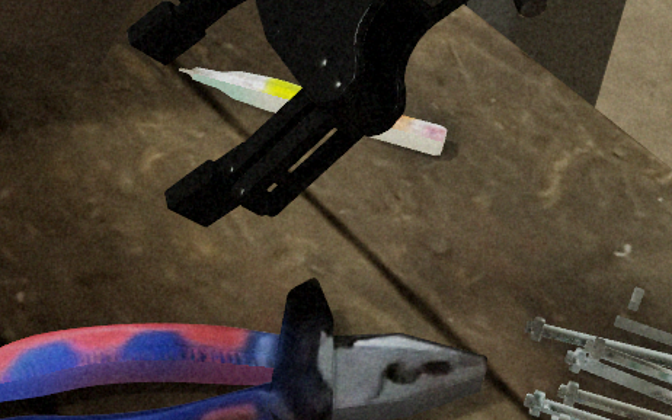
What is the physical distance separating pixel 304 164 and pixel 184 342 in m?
0.14

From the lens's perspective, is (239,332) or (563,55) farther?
(563,55)

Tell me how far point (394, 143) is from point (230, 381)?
162mm

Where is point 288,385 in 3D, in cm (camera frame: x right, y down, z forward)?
(-1.8, 6.6, 55.6)

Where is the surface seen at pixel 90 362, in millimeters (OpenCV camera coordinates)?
(-93, 58, 557)

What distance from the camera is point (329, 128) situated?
1.467 ft

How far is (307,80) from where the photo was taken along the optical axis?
0.43 metres

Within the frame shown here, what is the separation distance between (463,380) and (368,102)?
0.17 meters

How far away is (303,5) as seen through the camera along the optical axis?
0.44 metres

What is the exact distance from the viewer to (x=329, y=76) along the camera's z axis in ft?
1.40

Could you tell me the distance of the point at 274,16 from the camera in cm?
45.0

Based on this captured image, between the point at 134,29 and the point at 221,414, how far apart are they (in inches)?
5.76

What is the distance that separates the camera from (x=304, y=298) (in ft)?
1.93

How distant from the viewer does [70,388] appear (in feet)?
1.85

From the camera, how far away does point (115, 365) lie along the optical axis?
1.839 ft

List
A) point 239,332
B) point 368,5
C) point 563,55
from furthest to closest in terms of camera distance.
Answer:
point 563,55 > point 239,332 > point 368,5

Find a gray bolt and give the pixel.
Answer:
(668, 340)

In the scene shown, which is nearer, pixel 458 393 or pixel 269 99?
pixel 458 393
